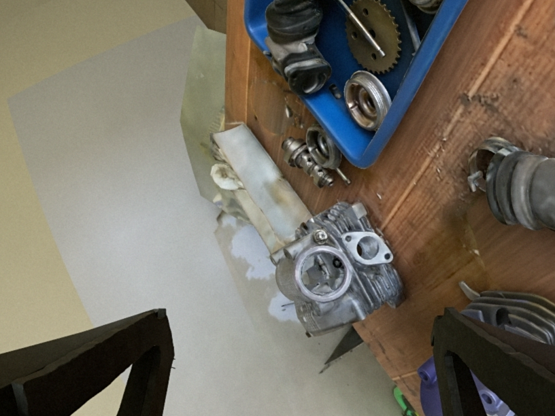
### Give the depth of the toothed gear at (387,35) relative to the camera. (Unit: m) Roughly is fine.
0.26

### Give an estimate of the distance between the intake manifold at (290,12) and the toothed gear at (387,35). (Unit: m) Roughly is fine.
0.08

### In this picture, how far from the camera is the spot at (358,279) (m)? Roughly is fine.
0.37

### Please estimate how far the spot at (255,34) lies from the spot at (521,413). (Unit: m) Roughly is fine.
0.38

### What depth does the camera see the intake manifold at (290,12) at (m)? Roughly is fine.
0.29

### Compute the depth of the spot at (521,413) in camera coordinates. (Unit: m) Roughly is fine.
0.06

